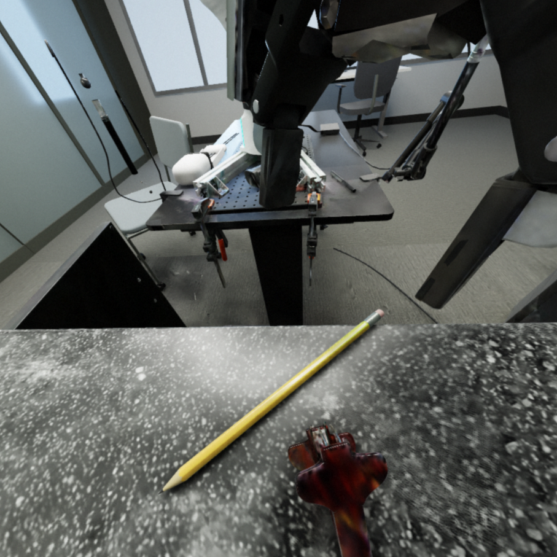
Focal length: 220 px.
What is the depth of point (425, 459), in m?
0.122
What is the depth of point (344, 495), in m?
0.090
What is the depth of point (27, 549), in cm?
11.3
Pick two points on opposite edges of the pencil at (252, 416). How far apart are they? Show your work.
Real size ~ 18.9 cm
Edges: (158, 494), (381, 310)
Size in the image = sqrt((381 - 158)**2 + (494 - 310)**2) = 289 px
